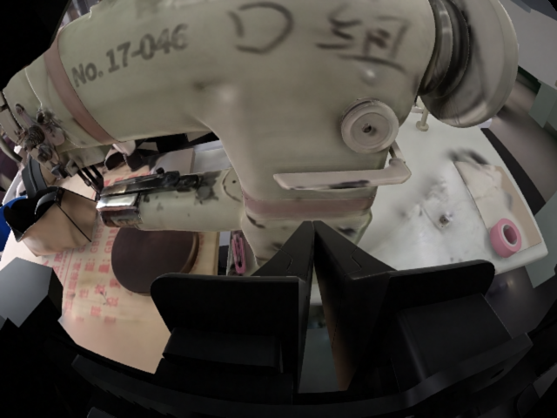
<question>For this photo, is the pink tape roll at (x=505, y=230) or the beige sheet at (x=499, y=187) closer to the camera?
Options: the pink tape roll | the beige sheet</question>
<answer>the pink tape roll</answer>
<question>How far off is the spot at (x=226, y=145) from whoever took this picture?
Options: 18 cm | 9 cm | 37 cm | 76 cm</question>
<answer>18 cm</answer>
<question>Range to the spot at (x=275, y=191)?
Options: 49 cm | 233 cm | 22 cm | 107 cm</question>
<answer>22 cm</answer>
